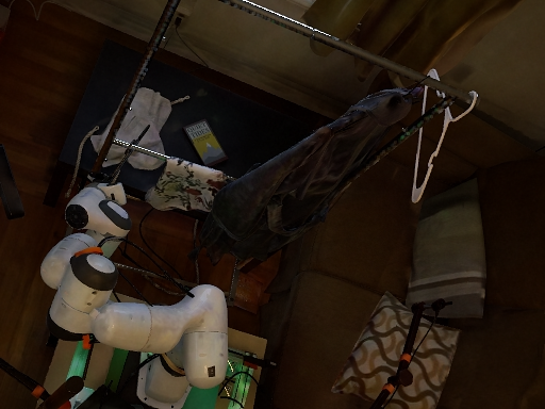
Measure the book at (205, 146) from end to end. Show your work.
True size ≈ 18.7 cm
Edge pixels: (193, 123), (216, 165)
Apparent size = √((216 - 193)² + (165 - 123)²) = 48 px
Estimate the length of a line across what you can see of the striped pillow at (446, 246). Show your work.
True size ≈ 29.8 cm
Edge pixels: (413, 243), (485, 250)
Apparent size = √((485 - 413)² + (250 - 243)²) = 72 px
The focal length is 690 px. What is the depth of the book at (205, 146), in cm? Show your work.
Distance = focal length × true size / apparent size = 690 × 18.7 / 48 = 268.8 cm
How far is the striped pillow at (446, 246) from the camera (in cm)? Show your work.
Distance = focal length × true size / apparent size = 690 × 29.8 / 72 = 285.6 cm
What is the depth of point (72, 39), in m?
3.133
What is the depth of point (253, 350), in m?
2.191
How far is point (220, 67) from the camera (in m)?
3.358
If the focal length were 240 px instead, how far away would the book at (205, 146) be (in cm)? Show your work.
Distance = focal length × true size / apparent size = 240 × 18.7 / 48 = 93.5 cm
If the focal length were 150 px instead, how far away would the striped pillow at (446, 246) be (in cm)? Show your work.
Distance = focal length × true size / apparent size = 150 × 29.8 / 72 = 62.1 cm
